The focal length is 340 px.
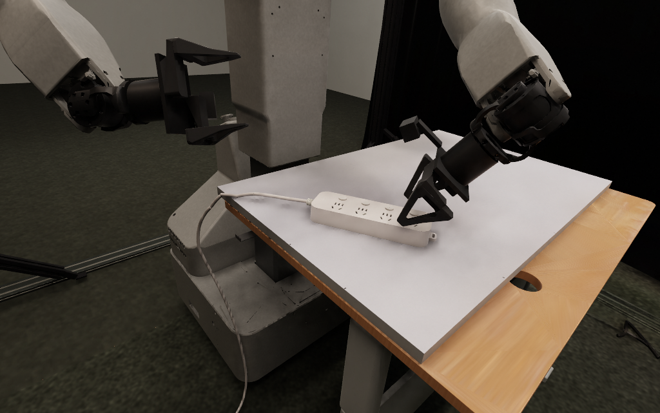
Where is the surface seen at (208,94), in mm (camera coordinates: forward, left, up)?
(555, 198, 182)

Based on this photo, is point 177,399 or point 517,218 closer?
point 517,218

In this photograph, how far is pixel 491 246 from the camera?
557mm

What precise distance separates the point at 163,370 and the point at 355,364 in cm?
78.5

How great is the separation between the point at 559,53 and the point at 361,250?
1.850m

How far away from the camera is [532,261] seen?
559 mm

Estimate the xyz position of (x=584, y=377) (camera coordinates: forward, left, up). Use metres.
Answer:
(1.091, -0.817, -0.547)

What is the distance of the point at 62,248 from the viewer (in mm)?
1493

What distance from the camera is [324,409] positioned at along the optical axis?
37.39 inches

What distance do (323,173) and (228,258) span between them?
47.6cm

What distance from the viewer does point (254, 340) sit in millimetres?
868

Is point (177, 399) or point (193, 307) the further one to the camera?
point (193, 307)

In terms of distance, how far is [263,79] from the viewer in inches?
28.29

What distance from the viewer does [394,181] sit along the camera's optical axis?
762 millimetres

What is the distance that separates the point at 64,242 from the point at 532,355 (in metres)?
1.827

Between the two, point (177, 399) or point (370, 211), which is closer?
point (370, 211)

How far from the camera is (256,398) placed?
965mm
